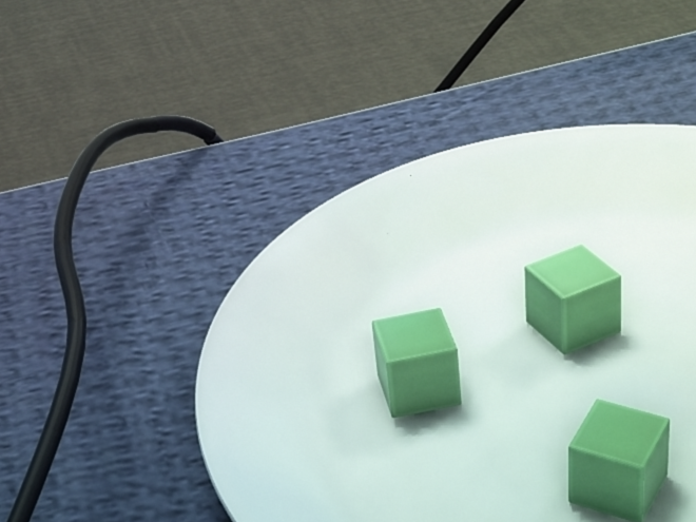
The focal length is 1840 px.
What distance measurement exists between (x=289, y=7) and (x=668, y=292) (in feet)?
5.750

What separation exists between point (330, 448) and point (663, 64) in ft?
0.764

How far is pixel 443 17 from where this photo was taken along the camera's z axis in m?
2.219

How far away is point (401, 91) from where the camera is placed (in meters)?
2.085

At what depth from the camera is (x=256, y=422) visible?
1.637 feet

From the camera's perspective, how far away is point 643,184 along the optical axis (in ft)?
1.921

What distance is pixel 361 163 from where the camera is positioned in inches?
24.55

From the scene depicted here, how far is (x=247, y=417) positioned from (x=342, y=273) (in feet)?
0.241

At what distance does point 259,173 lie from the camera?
62.3cm

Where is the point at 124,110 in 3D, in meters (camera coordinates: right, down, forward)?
(-0.254, -0.172, 2.091)

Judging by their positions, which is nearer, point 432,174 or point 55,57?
point 432,174

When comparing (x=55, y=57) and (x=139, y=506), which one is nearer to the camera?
(x=139, y=506)

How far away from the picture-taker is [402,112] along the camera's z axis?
2.128ft

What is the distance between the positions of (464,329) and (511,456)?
0.058m

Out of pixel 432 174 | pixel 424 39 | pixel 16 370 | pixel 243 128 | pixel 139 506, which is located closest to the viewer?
pixel 139 506

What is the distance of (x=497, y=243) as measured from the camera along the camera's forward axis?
1.886ft

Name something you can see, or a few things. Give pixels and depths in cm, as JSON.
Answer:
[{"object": "green cube", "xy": [588, 311], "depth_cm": 52.4}]

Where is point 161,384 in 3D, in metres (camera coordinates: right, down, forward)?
(-0.054, 0.036, 0.534)
